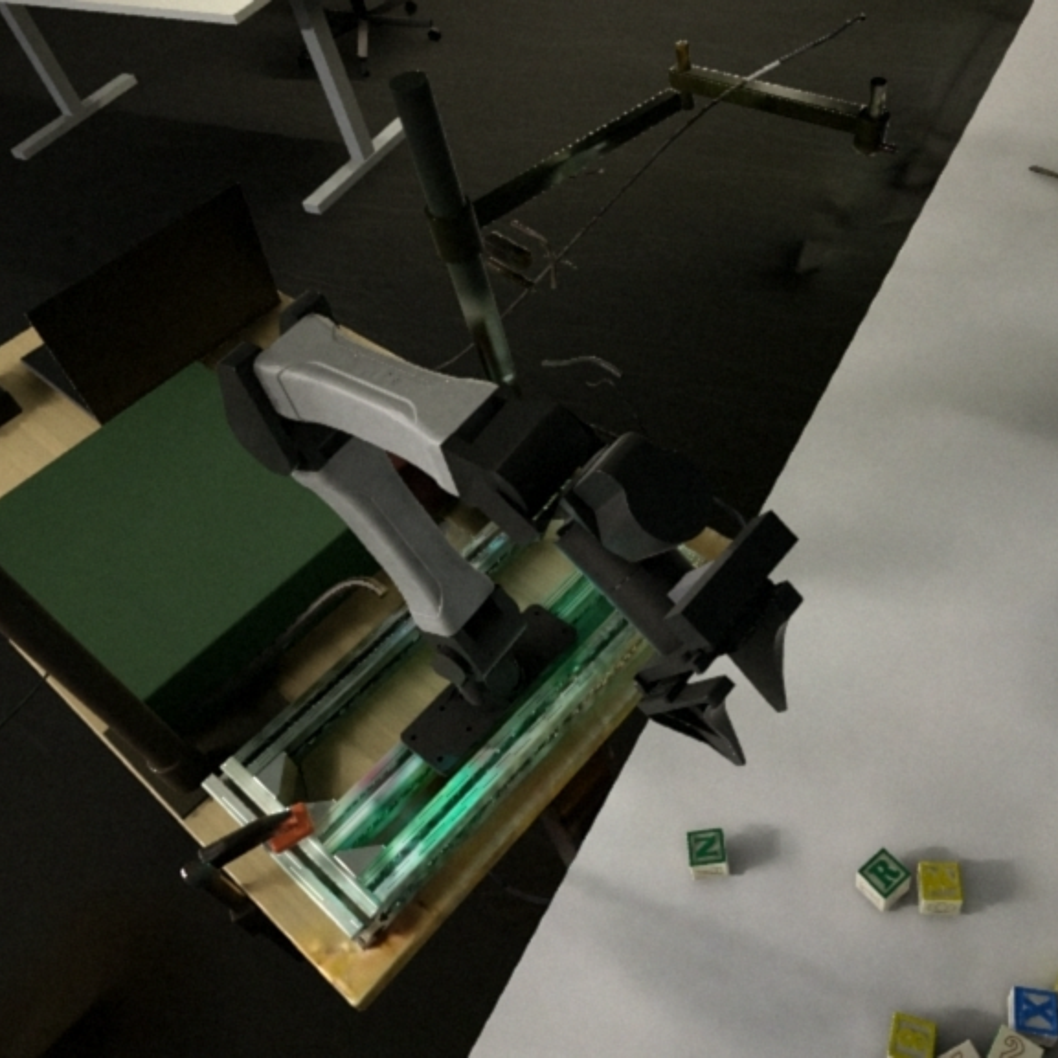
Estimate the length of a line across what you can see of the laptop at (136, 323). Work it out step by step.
Physical size ≈ 38.3 cm
Edges: (44, 381), (260, 246)
Apparent size = √((260 - 44)² + (381 - 246)²) = 255 px
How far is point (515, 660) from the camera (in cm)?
104.5
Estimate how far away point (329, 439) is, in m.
0.828
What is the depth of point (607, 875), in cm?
84.9
